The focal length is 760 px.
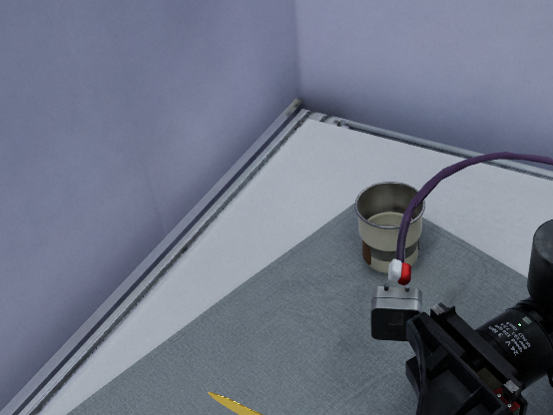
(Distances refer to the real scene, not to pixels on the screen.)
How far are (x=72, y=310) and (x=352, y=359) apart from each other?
1.068 ft

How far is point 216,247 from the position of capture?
95.3 centimetres

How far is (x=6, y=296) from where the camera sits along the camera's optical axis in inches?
30.60

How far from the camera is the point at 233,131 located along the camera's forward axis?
1068 mm

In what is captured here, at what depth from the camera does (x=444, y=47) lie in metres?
1.008

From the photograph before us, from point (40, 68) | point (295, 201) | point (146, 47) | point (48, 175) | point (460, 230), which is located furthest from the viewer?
point (295, 201)

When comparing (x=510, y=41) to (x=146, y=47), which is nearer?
(x=146, y=47)

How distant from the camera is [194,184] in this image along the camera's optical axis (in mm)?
1021

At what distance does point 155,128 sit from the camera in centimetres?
90.8

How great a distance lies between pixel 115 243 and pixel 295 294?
0.733 feet

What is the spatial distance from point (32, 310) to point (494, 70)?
641 millimetres

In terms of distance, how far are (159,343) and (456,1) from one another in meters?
0.556

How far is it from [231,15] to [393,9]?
0.719 feet

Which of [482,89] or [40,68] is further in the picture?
[482,89]

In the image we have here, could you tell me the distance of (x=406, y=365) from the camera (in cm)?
60.8

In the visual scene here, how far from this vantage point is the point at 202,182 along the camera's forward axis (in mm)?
1037

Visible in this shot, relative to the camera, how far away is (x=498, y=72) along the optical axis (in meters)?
0.987

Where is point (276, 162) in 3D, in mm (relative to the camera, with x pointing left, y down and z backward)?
(-1, -64, -1069)

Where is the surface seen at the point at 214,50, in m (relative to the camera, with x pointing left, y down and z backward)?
(0.079, -0.199, -0.965)

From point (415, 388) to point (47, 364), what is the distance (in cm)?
45.2

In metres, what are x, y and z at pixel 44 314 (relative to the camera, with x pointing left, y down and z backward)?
(0.253, 0.117, -0.836)

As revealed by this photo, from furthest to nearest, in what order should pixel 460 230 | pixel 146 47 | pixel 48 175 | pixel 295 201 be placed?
pixel 295 201 → pixel 460 230 → pixel 146 47 → pixel 48 175

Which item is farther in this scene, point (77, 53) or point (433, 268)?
point (433, 268)
